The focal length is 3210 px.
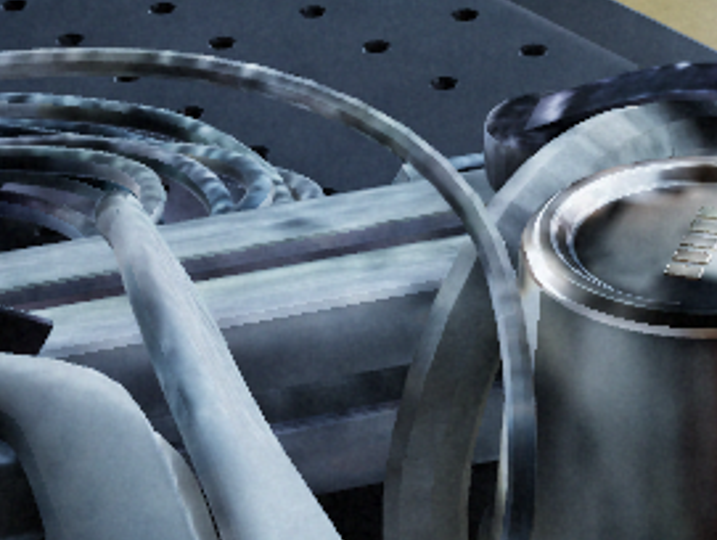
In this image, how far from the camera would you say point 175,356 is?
47.5 centimetres

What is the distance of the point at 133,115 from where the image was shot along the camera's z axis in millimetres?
677

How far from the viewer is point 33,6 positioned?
2.484 feet

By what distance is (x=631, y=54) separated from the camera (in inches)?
29.47

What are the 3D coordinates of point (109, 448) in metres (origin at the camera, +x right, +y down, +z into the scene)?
(-0.034, 0.025, 0.445)

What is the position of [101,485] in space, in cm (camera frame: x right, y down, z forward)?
(-3.5, 2.9, 43.7)

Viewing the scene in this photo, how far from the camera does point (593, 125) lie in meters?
0.552

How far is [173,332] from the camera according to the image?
18.87 inches

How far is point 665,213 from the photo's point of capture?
0.527 meters

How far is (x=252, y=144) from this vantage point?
689mm
